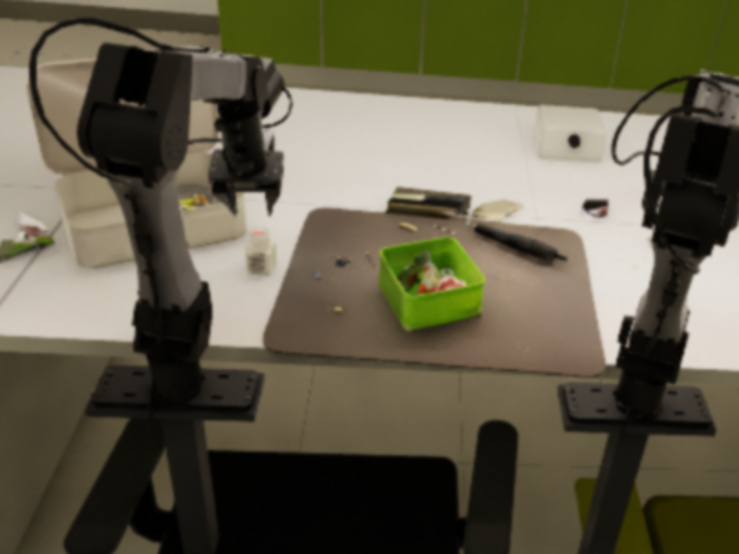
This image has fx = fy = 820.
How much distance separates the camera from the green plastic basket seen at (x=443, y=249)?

136 cm

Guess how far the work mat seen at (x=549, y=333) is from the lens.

126 cm

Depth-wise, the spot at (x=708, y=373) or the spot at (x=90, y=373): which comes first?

The spot at (x=708, y=373)

